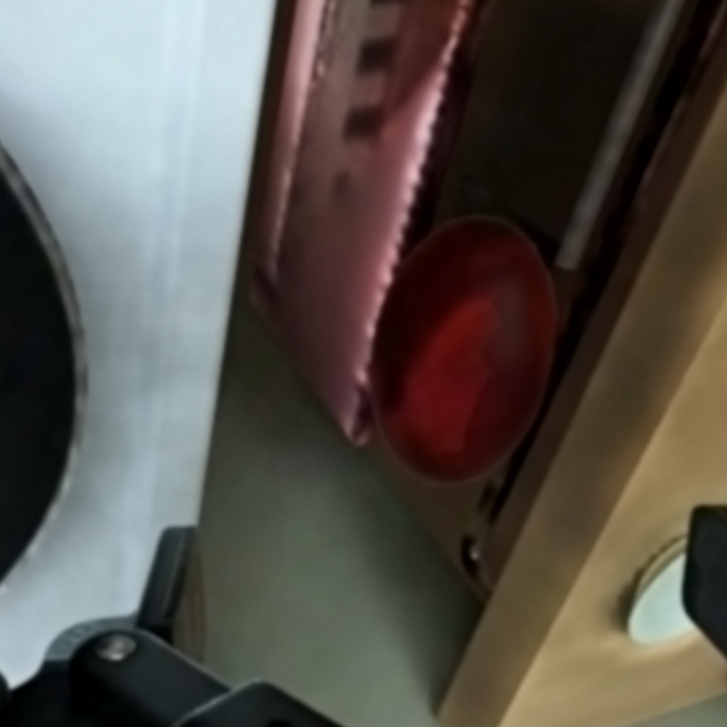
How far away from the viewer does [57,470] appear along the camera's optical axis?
0.639 feet

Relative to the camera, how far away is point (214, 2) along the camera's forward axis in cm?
19.3

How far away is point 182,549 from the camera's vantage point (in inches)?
5.24

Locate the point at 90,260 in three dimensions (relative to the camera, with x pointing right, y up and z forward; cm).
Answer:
(-7.2, 2.7, 21.8)

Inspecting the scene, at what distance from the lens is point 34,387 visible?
0.195 meters

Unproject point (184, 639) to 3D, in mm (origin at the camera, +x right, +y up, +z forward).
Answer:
(-26, -40, 120)

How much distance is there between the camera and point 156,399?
0.248 meters

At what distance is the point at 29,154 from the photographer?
0.196 m

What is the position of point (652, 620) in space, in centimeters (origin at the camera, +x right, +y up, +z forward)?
(16.3, -14.8, 49.5)

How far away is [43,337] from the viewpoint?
0.607ft

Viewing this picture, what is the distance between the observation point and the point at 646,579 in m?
0.462

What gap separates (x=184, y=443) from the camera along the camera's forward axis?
0.858ft
